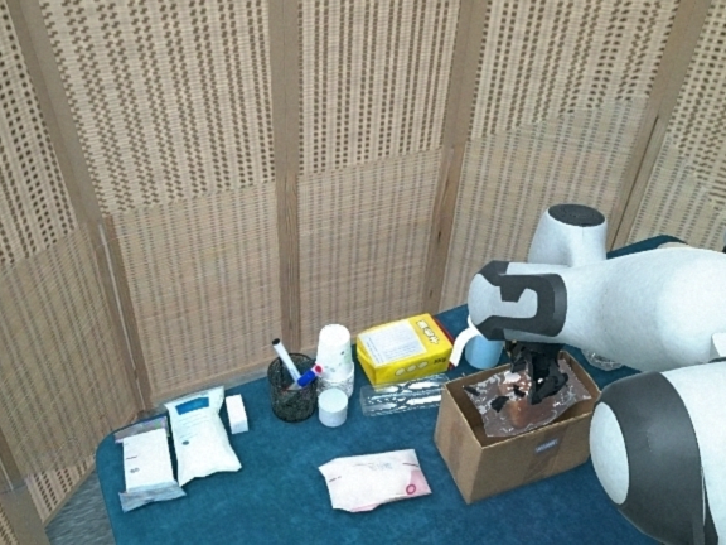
Find the real distance, not the image one, between the black mesh pen holder at [296, 413] and the clear plastic bottle at [411, 396].
Answer:
My estimate is 0.21 m.
Please tell me the depth of the clear plastic bottle at [411, 396] as seen from the camera.
Answer:
It's about 1.25 m away.
If I'm looking through this camera, how far away is the black mesh pen holder at [296, 413]?
Answer:
Depth: 1.23 m.
